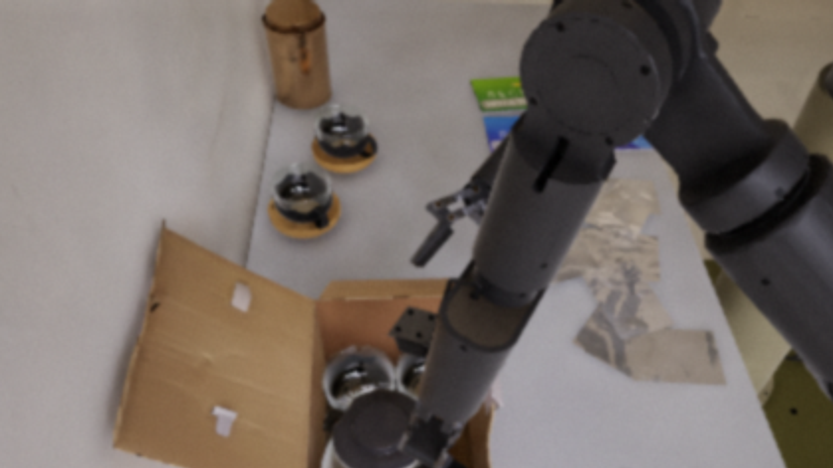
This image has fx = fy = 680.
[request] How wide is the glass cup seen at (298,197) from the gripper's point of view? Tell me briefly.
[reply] I'd say 72 mm.
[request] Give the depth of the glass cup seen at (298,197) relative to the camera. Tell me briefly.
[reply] About 914 mm.
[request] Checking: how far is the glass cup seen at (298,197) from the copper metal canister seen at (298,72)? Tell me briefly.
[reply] ~228 mm
